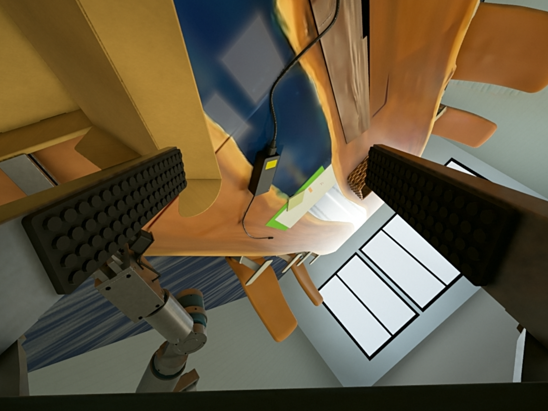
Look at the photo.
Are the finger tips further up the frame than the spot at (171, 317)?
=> Yes.
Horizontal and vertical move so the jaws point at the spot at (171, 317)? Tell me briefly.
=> It needs 16.6 cm to the left and 28.0 cm down.
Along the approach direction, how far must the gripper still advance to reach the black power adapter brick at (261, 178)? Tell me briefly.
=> Roughly 38.6 cm ahead of the tips.
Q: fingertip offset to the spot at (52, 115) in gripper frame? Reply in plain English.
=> 24.3 cm to the left, 1.8 cm up and 13.2 cm forward in the hand's frame.
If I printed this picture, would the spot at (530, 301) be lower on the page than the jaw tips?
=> Yes.
